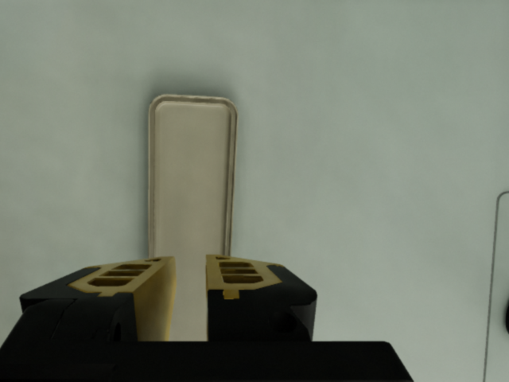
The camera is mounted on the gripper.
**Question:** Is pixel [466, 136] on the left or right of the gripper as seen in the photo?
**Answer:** Right, that's it.

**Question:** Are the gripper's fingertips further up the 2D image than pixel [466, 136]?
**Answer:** No.

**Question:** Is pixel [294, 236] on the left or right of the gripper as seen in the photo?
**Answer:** Right, that's it.

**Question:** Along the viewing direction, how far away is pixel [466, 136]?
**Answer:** Estimated at 24.1 cm.

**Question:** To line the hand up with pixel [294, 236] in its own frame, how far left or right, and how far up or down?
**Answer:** Shift 6.3 cm right and 3.1 cm down.

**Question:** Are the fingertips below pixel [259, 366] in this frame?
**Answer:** No.

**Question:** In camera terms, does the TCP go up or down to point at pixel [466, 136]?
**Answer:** Up, toward pixel [466, 136].

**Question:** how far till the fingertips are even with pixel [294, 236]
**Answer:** Approximately 9.5 cm.

